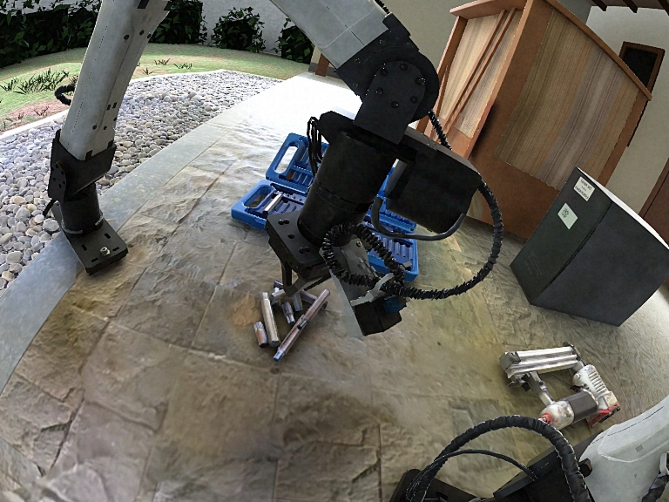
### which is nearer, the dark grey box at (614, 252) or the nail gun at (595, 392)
the nail gun

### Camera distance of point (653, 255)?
roughly 16.8 inches

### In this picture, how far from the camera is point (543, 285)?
roughly 20.4 inches

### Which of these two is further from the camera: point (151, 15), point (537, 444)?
point (537, 444)

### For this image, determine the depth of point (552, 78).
roughly 19.1 inches

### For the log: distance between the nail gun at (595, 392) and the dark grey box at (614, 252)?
roughly 11.5 inches

